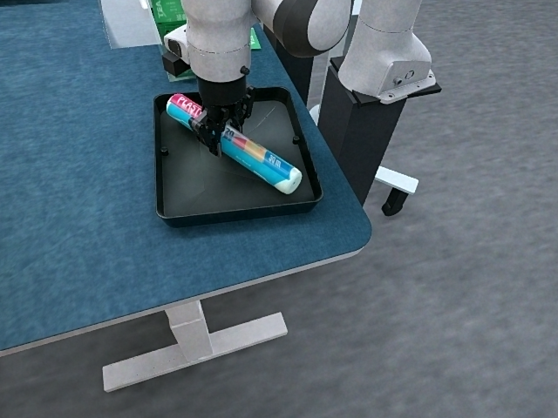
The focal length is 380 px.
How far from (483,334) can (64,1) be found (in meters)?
1.602

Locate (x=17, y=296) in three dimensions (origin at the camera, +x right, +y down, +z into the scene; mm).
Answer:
(-368, 123, 541)

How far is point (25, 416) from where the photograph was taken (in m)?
1.074

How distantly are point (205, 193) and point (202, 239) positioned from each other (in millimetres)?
90

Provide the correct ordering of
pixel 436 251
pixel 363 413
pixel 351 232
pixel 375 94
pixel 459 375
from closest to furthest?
1. pixel 351 232
2. pixel 375 94
3. pixel 363 413
4. pixel 459 375
5. pixel 436 251

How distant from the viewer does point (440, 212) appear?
1581 millimetres

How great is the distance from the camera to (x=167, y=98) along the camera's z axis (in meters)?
0.760

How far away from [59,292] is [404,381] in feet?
3.410

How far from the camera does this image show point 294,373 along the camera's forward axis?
46.63 inches

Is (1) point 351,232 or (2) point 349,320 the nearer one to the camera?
(1) point 351,232

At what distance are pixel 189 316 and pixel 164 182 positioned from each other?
1.240 ft

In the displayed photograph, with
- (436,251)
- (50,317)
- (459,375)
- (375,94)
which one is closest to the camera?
(50,317)

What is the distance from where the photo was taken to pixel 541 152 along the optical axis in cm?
182.7

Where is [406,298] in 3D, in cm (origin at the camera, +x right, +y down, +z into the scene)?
(45.0, 31.5, 135.2)

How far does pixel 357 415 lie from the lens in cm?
112.7

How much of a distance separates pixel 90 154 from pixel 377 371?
40.27 inches

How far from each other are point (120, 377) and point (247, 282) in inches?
30.39

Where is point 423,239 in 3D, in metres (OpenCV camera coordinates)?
(0.564, 0.118, 1.501)

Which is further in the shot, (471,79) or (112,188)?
(471,79)

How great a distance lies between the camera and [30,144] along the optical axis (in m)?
0.706

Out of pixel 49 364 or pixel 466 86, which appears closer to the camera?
pixel 49 364

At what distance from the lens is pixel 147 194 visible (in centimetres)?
65.7

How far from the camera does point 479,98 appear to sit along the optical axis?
2040 mm
